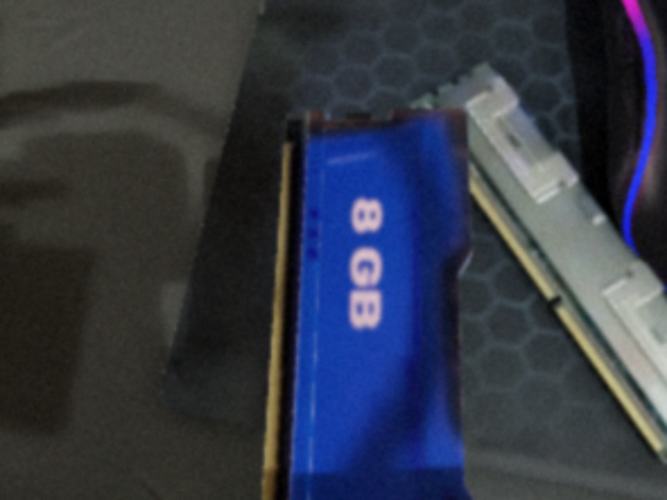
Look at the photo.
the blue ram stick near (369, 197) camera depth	11.0 cm
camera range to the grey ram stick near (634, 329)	18.0 cm
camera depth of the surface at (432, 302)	10.2 cm
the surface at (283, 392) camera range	10.0 cm
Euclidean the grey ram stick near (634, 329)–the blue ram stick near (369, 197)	11.1 cm
